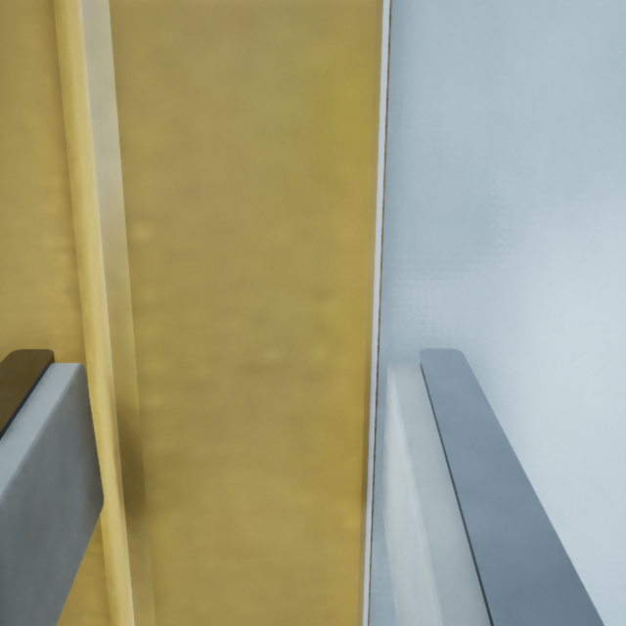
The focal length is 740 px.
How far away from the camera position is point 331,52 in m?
0.06

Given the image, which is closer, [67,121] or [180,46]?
[180,46]

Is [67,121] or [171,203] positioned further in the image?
[67,121]

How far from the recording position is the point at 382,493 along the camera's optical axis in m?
0.08

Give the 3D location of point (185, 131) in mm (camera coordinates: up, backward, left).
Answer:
(15, -62, 11)

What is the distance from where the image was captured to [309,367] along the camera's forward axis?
0.07 meters

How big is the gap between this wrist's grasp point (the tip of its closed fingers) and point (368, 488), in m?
0.01

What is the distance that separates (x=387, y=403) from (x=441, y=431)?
13mm

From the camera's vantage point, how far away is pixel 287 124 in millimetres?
63

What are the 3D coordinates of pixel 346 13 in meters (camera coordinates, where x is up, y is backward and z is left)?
(0.025, -0.062, -0.003)

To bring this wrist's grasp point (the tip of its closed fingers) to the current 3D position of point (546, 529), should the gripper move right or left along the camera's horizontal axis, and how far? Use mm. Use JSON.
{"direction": "right", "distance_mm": 23}

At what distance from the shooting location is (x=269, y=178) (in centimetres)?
6.4

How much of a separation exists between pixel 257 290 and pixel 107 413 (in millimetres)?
29

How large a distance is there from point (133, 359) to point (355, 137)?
2.8 centimetres

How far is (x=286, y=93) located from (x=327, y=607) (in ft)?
0.17

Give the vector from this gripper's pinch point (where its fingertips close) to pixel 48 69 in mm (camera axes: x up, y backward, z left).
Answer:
(42, -14, 25)

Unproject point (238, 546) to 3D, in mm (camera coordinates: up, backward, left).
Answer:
(-24, -75, 8)

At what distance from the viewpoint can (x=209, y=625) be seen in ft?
0.26

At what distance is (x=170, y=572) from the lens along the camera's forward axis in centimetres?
7.5

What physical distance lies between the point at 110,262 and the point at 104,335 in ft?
0.04

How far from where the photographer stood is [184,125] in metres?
0.06

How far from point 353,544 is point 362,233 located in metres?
0.03

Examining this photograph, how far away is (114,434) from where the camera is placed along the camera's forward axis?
0.08 meters

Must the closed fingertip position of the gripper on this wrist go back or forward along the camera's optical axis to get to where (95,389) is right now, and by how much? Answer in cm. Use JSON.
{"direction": "forward", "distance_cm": 2.5}

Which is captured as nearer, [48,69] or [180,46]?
[180,46]
